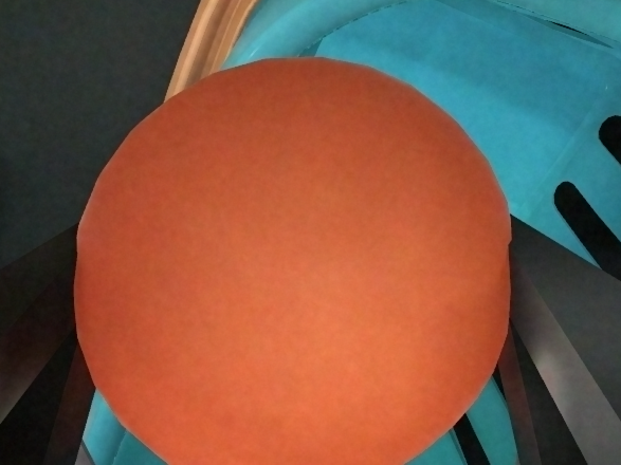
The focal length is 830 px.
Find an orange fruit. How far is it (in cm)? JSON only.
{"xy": [224, 293], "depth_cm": 8.6}
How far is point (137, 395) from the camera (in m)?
0.092
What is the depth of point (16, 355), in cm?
8.6
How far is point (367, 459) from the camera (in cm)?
9.6
